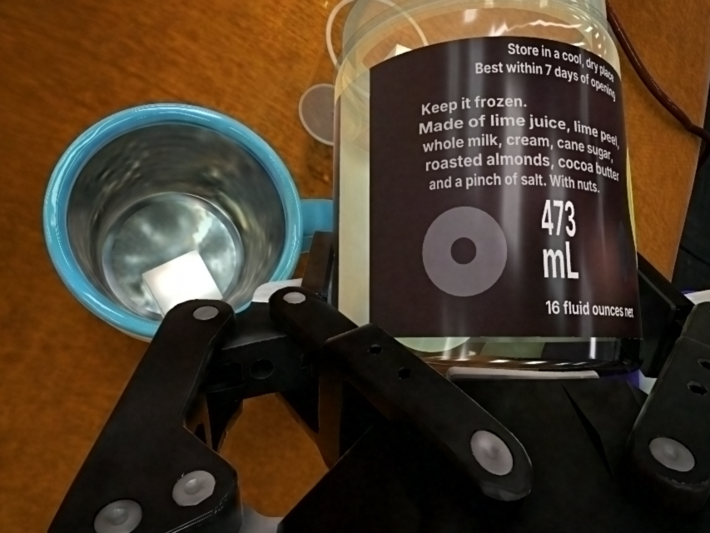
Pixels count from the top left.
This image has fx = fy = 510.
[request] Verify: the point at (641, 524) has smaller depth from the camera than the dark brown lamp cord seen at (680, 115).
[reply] Yes.
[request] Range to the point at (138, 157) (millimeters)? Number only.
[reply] 199
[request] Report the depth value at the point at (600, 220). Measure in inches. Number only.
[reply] 4.5
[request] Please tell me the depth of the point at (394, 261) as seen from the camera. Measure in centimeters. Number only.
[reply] 11.6
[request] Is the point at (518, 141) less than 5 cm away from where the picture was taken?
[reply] No.
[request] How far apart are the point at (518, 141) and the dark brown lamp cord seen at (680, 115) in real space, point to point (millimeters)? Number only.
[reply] 394
